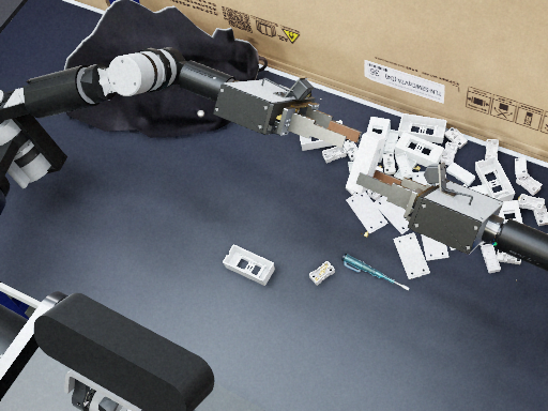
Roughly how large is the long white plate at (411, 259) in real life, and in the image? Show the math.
Physical span ≈ 7.8 cm
Edges: (403, 235), (420, 277)
Span in pixels = √((420 − 403)² + (277 − 235)²) = 45 px
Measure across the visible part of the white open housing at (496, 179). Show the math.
Physical span ≈ 3.7 cm
Edges: (486, 185), (506, 174)
Span in pixels = √((506 − 486)² + (185 − 174)²) = 23 px
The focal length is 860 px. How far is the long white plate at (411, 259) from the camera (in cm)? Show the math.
Distance = focal length × physical span ÷ span in pixels = 860 × 7.8 ÷ 45 = 149.1 cm
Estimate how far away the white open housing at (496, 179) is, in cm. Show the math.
Distance = focal length × physical span ÷ span in pixels = 860 × 3.7 ÷ 23 = 138.3 cm
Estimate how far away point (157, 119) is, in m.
1.585
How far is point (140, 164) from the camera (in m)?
1.565
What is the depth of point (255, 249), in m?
1.450
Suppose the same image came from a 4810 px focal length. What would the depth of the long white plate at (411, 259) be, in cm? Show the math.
Distance = focal length × physical span ÷ span in pixels = 4810 × 7.8 ÷ 45 = 833.7 cm
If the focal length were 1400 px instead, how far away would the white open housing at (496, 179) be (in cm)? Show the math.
Distance = focal length × physical span ÷ span in pixels = 1400 × 3.7 ÷ 23 = 225.2 cm
